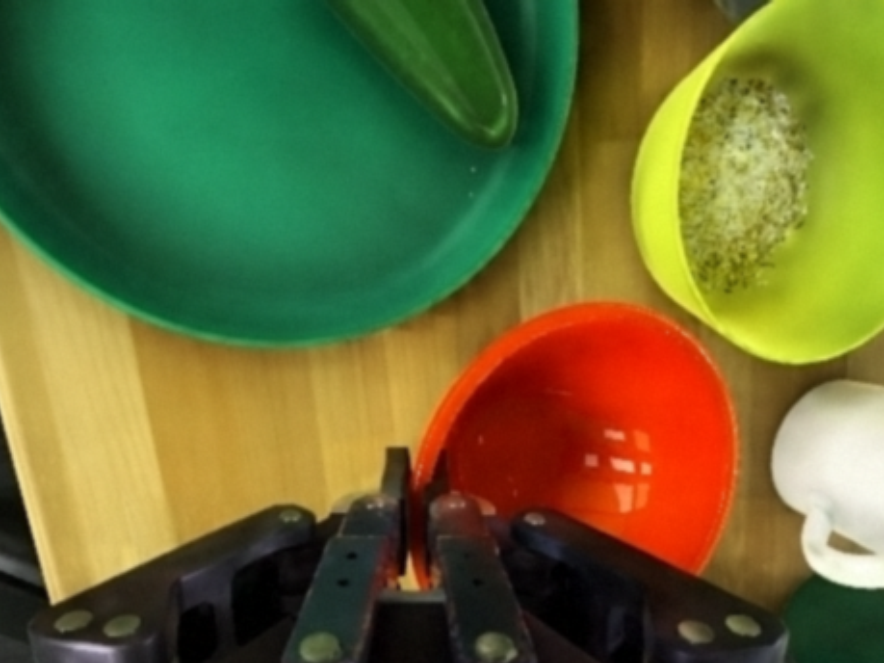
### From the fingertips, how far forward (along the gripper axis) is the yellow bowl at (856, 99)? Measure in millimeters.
Approx. 78 mm.

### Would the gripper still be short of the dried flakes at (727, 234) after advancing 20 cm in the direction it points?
No.

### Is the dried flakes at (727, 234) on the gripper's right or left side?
Right.

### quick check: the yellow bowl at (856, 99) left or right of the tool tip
Right.

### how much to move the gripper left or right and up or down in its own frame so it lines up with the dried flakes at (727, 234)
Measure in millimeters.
122 mm to the right, 70 mm up.

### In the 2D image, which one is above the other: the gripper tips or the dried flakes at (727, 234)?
The dried flakes at (727, 234).

